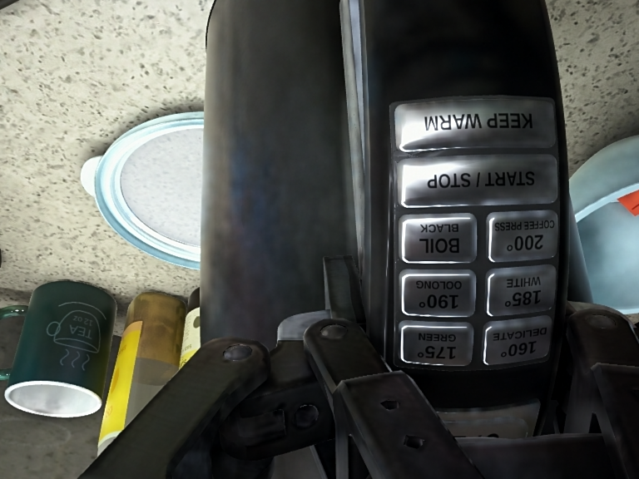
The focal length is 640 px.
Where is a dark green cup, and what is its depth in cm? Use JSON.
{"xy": [73, 350], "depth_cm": 58.4}
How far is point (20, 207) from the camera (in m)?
0.53
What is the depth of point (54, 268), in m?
0.60
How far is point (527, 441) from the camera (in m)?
0.10
